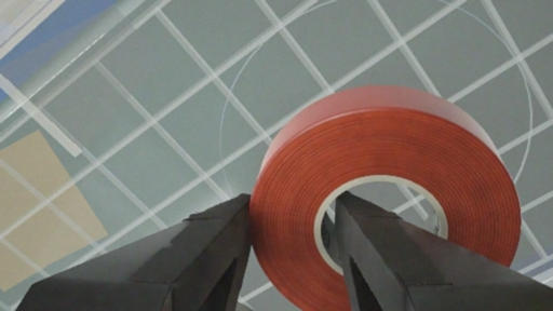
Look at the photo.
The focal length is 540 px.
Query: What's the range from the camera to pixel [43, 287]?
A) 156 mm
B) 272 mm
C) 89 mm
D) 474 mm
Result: C
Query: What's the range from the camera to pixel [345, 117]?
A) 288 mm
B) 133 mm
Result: B
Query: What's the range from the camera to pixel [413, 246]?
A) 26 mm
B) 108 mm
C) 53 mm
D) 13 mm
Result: B
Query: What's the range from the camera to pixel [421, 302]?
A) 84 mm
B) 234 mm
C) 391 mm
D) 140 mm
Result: A
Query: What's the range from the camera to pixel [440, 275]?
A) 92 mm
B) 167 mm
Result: A
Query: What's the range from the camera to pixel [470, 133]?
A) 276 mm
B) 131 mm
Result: B
